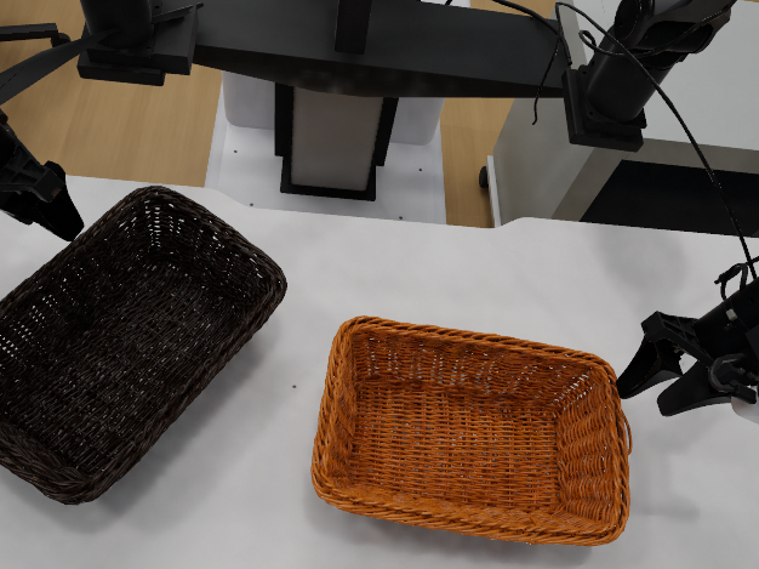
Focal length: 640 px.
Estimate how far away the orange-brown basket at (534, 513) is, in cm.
61.3
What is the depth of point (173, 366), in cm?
67.7
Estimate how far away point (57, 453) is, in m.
0.61
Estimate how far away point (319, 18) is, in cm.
85.6
